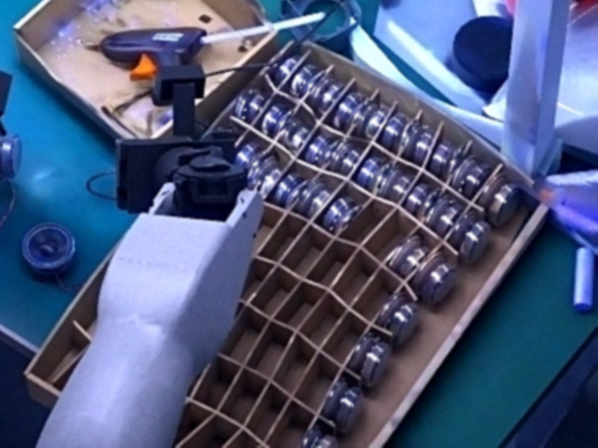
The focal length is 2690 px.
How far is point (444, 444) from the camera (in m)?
2.634
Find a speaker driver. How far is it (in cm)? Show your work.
Location: (2, 156)
Endpoints: (0, 179), (6, 135)
Size in pixels = sqrt((6 - 0)^2 + (179 - 135)^2) = 44 px
True size: about 4.7 cm
Depth = focal length * true size / size in pixels = 2690 * 4.7 / 44 = 287.3 cm
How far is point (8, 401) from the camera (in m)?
3.503
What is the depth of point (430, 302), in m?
2.692
